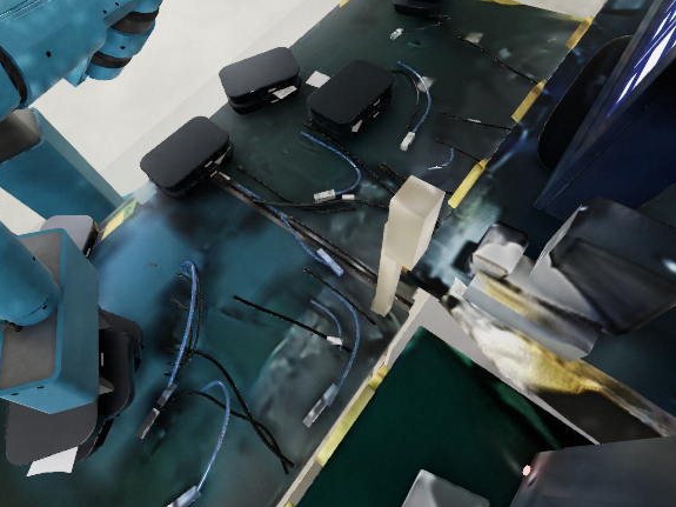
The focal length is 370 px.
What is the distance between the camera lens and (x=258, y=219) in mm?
657

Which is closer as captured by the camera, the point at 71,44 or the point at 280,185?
the point at 71,44

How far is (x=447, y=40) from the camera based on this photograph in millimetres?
835

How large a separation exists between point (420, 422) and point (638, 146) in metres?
0.292

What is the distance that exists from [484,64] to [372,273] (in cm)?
53.2

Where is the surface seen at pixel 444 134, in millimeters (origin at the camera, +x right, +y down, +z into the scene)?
(196, -226, 718)

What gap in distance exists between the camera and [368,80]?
71.2 cm

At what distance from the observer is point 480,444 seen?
1.159ft

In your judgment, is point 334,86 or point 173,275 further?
point 334,86

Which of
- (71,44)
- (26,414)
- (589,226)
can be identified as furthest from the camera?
(26,414)

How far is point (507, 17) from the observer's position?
856 millimetres

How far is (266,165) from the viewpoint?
0.710 m

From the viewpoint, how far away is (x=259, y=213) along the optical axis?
662 mm

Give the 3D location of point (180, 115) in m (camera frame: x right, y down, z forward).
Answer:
(-0.850, -0.742, 1.870)

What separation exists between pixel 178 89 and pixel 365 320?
197.2 cm

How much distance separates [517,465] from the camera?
34.6 centimetres

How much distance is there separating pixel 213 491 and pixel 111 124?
2.043 metres
